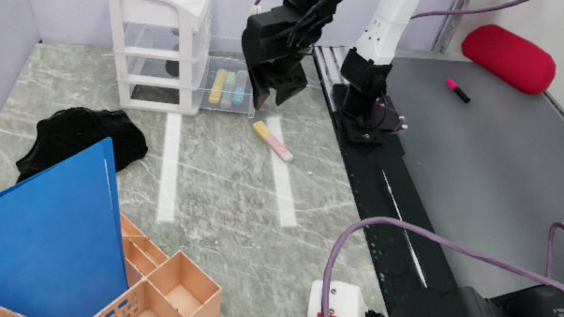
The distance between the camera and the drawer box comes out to 86.5 cm.
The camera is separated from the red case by 114.9 cm.
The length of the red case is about 22.6 cm.
